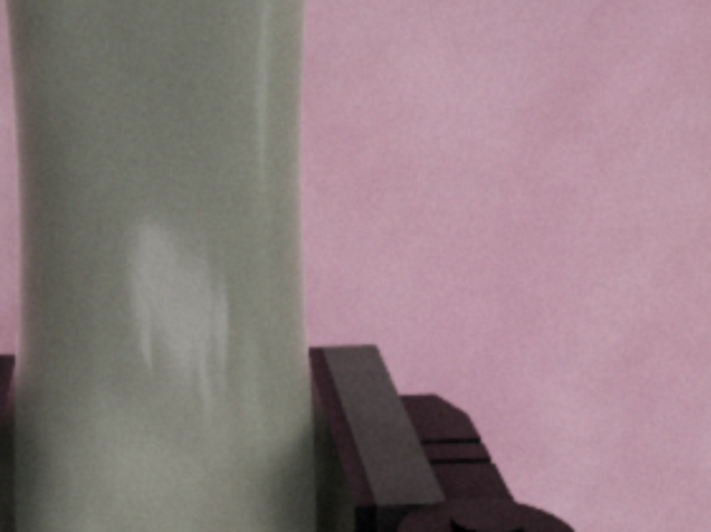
[request] Range to the point at (332, 485)?
A: 8 cm
B: 13 cm
C: 5 cm
D: 22 cm
[reply] B
[request] How far is the lint roller located at (155, 376) from me, looking through this camera?
A: 13 cm
B: 7 cm
[reply] A
[request] Find the depth of the point at (256, 442).
A: 6 cm
B: 13 cm
[reply] B
[request] Order the point at (345, 363) and the point at (158, 244) by distance to the camera: which is closest?
A: the point at (345, 363)
B: the point at (158, 244)
[reply] B
